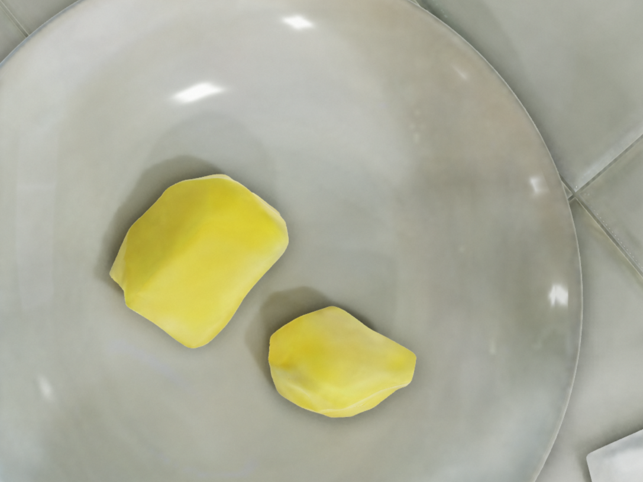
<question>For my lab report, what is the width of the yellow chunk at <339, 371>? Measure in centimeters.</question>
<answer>roughly 4.1 centimeters</answer>
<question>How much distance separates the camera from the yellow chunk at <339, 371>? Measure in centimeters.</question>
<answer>roughly 57.7 centimeters</answer>
